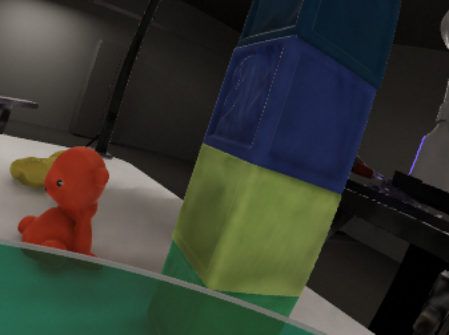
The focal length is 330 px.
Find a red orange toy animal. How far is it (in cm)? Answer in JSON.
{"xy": [73, 230], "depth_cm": 21.7}
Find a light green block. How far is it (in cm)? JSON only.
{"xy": [240, 216], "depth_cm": 12.7}
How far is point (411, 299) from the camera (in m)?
0.348
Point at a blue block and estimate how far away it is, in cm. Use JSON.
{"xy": [307, 93], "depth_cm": 12.1}
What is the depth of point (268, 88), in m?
0.122
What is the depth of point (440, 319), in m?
0.229
